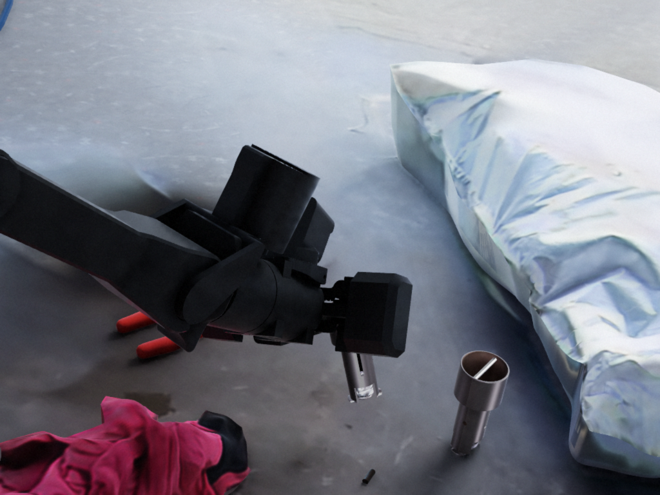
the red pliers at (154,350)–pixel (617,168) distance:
531 millimeters
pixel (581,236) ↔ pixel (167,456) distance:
471 millimeters
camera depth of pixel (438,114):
1272 millimeters
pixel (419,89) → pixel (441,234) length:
207 millimeters
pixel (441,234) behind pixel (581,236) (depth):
214 millimeters
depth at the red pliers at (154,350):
964 millimeters
